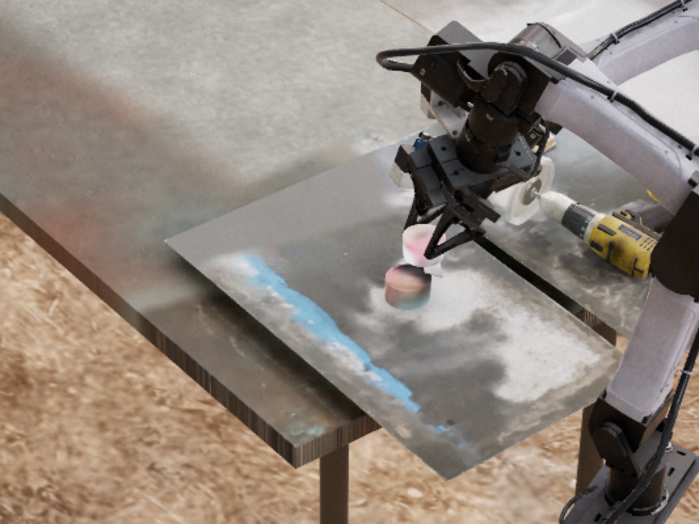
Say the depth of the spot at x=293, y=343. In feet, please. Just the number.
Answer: 8.6
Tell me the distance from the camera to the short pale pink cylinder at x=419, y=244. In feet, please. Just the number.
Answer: 8.7
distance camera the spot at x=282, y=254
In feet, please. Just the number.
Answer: 9.1
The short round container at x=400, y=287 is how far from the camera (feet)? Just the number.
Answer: 8.8
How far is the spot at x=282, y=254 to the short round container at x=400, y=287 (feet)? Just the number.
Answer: 0.6
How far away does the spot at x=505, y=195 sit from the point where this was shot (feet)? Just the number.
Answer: 9.4
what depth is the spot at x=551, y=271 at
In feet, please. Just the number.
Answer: 9.0
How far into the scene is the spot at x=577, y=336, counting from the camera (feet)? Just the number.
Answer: 8.7
